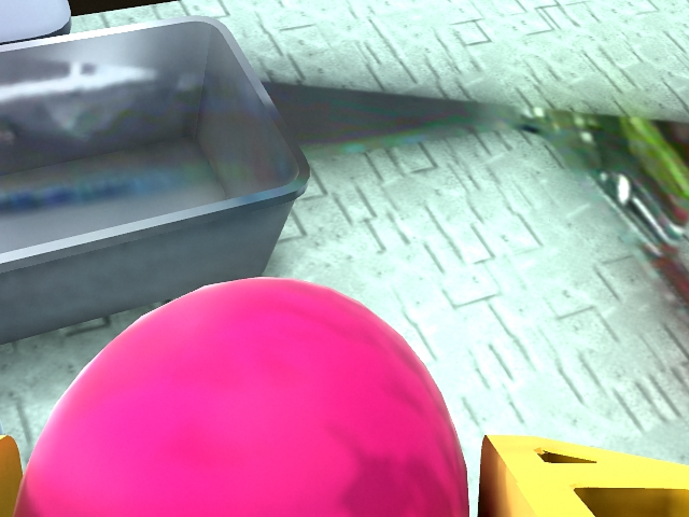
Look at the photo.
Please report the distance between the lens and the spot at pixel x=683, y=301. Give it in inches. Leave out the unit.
20.6
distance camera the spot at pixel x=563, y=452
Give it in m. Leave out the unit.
0.088
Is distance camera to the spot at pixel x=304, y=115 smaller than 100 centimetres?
yes
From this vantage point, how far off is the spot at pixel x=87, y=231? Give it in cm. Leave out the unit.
48.8
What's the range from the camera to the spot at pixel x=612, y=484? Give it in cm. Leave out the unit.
7.7
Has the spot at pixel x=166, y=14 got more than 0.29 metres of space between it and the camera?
yes
